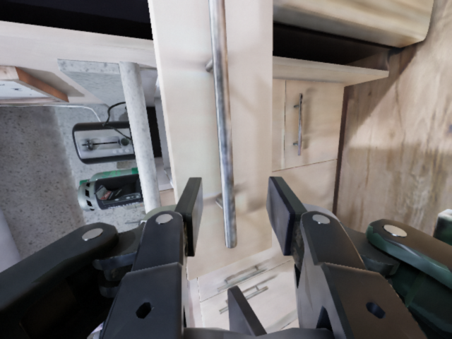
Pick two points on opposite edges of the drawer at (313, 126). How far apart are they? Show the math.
True span ≈ 29.6 cm
Edge pixels: (312, 163), (315, 81)
Span in the image = √((315 - 312)² + (163 - 81)²) = 82 px
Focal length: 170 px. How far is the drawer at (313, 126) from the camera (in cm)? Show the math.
Depth = focal length × true span / span in the image = 170 × 29.6 / 82 = 61.4 cm
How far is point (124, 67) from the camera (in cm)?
36.0
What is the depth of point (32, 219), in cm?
81.6
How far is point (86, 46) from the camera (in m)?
0.288
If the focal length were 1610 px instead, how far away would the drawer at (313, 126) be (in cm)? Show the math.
Depth = focal length × true span / span in the image = 1610 × 29.6 / 82 = 581.2 cm
